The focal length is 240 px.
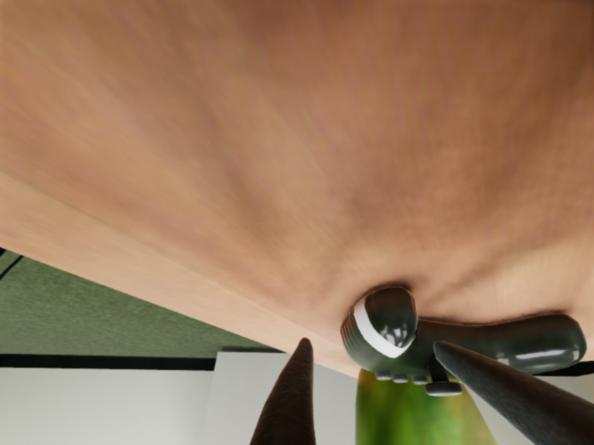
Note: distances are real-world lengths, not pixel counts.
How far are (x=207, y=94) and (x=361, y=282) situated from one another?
11.7 centimetres

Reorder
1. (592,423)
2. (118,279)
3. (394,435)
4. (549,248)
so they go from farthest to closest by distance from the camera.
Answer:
(394,435) > (118,279) > (549,248) > (592,423)

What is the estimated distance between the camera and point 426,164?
7.7 centimetres

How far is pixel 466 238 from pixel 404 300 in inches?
1.73

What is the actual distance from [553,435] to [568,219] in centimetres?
7.6

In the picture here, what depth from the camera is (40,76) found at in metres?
0.058

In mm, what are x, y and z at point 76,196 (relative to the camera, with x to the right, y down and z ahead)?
(-80, -9, 88)

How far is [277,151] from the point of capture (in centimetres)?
7.3

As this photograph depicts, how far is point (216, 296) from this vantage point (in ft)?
0.499

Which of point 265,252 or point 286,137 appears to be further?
point 265,252

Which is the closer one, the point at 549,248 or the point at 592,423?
the point at 592,423

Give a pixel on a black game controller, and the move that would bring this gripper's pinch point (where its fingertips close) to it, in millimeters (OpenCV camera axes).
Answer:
(560, 341), offset (129, 6, 18)

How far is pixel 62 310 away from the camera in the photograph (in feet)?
4.559

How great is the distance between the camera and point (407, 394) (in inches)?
8.86

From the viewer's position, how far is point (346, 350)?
168mm

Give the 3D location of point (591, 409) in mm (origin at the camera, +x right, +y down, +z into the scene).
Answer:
(82, 53, 68)

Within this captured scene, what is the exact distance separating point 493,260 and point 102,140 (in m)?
0.166

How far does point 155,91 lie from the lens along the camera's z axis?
0.199ft
